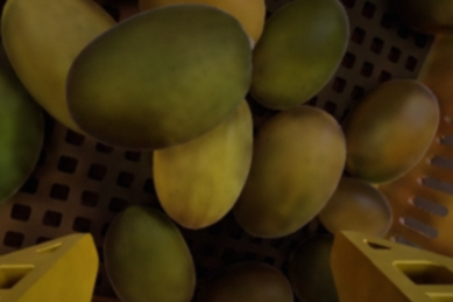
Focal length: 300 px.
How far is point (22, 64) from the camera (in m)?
0.137
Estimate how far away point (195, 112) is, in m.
0.115
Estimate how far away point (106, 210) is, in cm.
20.3
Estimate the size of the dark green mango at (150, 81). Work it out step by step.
Physical size ≈ 7.8 cm
Endpoints: (67, 109), (253, 47)
Apparent size = sqrt((253 - 67)^2 + (109 - 47)^2) = 196 px
